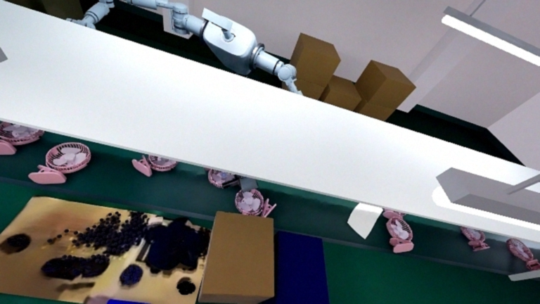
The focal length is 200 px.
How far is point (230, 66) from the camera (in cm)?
137.5
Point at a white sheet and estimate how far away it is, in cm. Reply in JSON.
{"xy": [361, 219], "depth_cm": 134.5}
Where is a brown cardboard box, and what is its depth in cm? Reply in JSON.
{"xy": [245, 280], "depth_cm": 71.0}
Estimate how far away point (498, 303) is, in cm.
124.8
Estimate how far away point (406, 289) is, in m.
1.128
